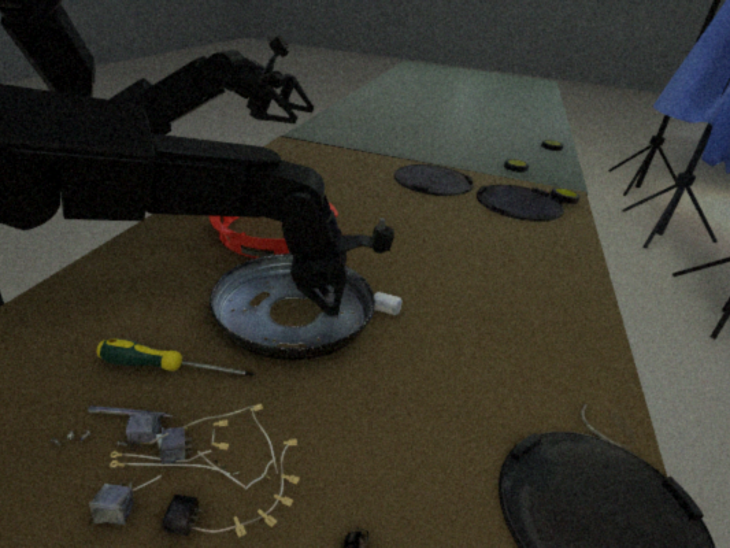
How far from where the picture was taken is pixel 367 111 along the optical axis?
1809 mm

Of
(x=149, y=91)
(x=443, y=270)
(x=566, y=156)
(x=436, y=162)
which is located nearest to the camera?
(x=443, y=270)

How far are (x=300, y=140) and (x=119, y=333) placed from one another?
0.936 m

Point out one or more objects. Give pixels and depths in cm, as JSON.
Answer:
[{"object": "black switch", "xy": [180, 511], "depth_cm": 43.0}, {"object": "grey connector block", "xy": [166, 444], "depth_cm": 48.5}, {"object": "dark grey disc", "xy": [499, 199], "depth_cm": 118.1}]

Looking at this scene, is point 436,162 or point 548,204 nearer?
point 548,204

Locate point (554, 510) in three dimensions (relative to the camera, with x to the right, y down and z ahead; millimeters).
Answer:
(191, 239, 493)

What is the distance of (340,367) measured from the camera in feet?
2.092

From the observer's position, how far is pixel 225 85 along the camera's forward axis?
94.1 centimetres

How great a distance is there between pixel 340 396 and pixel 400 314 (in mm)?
199

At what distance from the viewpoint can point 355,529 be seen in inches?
17.96

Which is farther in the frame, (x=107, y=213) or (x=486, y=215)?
(x=486, y=215)

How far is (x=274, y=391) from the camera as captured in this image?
0.592 meters

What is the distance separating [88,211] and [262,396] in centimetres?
28.3

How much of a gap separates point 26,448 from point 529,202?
1.083 meters

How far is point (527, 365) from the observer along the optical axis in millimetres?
680

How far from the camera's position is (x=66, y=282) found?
0.735 m

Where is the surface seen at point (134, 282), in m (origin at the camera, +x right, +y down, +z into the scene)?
(-0.366, 0.014, 0.752)

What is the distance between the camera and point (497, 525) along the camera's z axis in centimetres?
47.5
